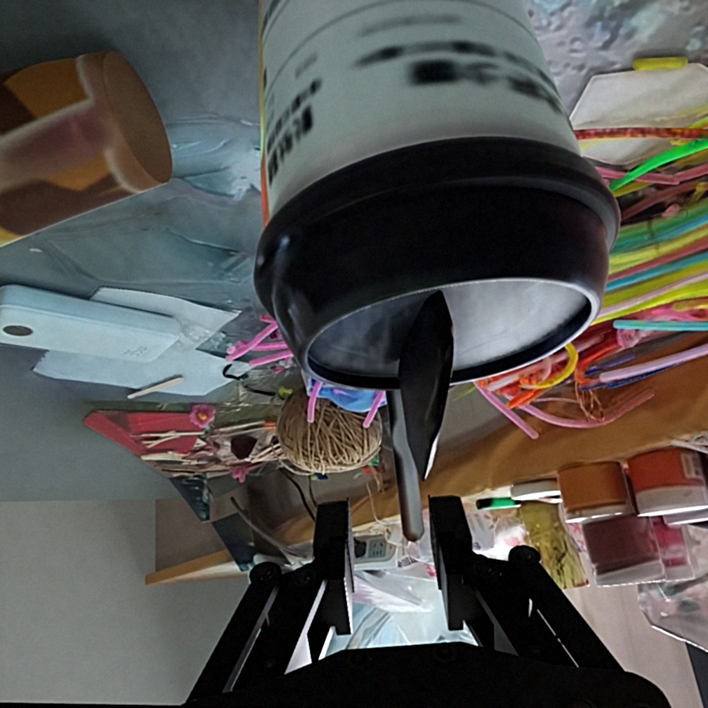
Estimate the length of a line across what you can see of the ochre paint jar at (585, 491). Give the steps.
Real size ≈ 6.3 cm
Endpoints: (560, 496), (626, 484)
Size in the image = √((626 - 560)² + (496 - 484)²) = 67 px
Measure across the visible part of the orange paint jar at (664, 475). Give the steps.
Real size ≈ 6.2 cm
Endpoints: (659, 449), (672, 512)
Size in the image = √((672 - 659)² + (512 - 449)²) = 64 px
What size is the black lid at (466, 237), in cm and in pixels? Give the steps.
Real size ≈ 8.0 cm
Endpoints: (315, 379), (562, 147)
Size in the image = √((562 - 315)² + (379 - 147)²) = 339 px
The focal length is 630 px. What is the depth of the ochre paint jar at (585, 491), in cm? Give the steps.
Depth = focal length × real size / size in the image = 630 × 6.3 / 67 = 59.2 cm
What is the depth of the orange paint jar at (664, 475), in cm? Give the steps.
Depth = focal length × real size / size in the image = 630 × 6.2 / 64 = 61.0 cm
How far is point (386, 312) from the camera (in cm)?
13.7
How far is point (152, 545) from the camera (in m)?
1.97
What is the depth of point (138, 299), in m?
0.52
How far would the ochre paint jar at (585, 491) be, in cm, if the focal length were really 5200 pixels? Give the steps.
Depth = focal length × real size / size in the image = 5200 × 6.3 / 67 = 489.0 cm
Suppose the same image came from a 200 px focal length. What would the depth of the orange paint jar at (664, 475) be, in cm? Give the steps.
Depth = focal length × real size / size in the image = 200 × 6.2 / 64 = 19.4 cm
